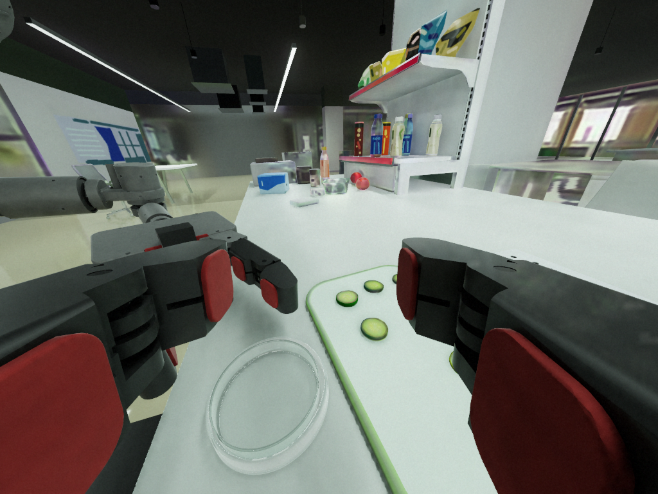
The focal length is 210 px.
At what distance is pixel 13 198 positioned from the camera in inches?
13.90

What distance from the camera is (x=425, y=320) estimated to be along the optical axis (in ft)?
0.309

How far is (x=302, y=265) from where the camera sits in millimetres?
426

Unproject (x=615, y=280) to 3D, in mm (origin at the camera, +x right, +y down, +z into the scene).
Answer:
(475, 55, 344)

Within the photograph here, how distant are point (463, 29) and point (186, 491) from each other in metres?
1.418

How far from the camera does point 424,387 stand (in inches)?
7.74

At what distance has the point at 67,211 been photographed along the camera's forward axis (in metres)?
0.396

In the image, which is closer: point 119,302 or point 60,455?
point 60,455

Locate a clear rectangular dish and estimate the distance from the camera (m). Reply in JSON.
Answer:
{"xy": [329, 184], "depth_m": 1.050}

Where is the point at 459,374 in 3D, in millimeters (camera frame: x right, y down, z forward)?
(48, 47, 76)

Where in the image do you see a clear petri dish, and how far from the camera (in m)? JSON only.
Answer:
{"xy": [257, 390], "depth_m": 0.185}

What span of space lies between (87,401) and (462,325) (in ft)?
0.347

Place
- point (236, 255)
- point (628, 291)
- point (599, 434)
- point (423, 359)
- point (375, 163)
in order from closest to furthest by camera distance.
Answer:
point (599, 434) < point (423, 359) < point (236, 255) < point (628, 291) < point (375, 163)

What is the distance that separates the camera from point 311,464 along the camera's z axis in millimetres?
156

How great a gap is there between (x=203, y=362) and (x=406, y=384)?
221 millimetres

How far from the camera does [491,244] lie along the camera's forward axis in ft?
1.585

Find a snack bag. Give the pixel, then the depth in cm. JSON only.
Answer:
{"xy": [430, 38], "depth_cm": 83.5}

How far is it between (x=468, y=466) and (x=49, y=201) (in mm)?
687

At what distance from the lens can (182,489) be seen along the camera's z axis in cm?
14.7

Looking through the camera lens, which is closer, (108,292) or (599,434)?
(599,434)
